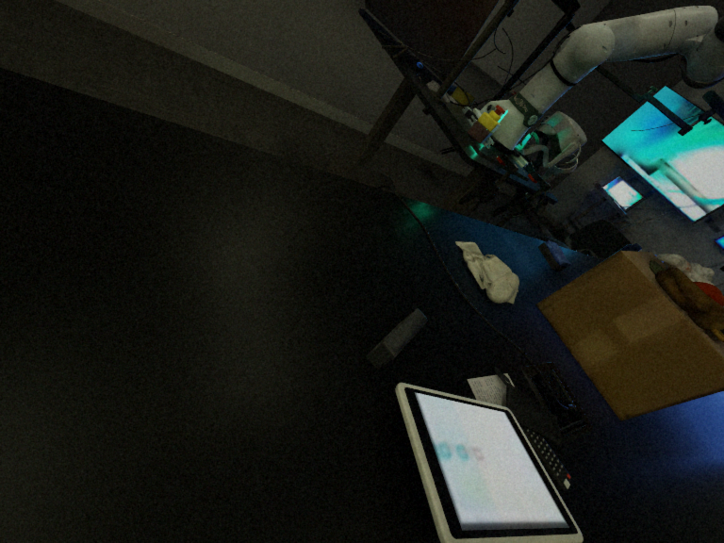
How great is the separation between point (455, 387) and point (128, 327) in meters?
0.509

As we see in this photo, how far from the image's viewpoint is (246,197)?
59.5 cm

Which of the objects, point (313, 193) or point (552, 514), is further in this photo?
point (313, 193)

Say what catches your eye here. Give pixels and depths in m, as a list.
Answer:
- large cardboard box (616,322): 0.847 m
- small yellow block (486,124): 1.062 m
- brown plush toy (710,317): 0.748 m
- small dark block (395,344): 0.499 m
- tablet (496,494): 0.418 m

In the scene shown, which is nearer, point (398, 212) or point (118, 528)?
point (118, 528)

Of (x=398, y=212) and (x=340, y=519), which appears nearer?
(x=340, y=519)

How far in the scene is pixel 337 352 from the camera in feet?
1.638

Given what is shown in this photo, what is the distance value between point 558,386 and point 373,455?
0.587m

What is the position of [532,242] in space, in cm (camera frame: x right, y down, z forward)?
(70.6, -11.9, 135.5)

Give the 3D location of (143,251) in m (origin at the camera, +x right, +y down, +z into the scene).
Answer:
(-0.286, -0.027, 0.429)

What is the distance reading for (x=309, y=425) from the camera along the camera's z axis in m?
0.409

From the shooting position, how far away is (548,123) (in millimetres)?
1210

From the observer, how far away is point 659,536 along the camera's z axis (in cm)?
65.0

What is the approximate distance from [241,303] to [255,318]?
2.9 cm

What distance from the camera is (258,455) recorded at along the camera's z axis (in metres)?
0.359

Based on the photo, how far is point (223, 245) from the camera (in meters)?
0.504

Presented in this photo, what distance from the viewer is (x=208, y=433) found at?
34.7cm

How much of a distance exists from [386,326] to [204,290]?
0.305m
